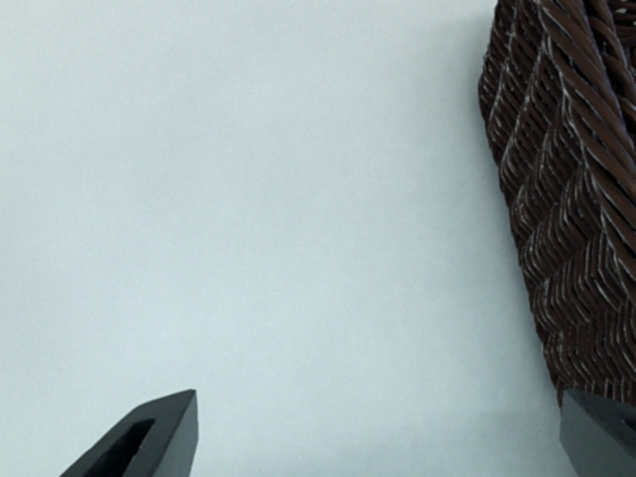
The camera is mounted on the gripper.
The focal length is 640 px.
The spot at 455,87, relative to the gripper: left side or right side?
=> My answer: right.
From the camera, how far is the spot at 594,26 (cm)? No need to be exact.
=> Roughly 17 cm.
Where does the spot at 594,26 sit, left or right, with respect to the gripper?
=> Easy: right.
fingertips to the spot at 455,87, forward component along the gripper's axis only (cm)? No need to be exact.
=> Approx. 20 cm.
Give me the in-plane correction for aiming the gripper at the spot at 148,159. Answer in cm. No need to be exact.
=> That's 8 cm left and 2 cm up.
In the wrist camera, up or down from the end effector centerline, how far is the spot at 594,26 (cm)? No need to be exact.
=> Go 6 cm up.
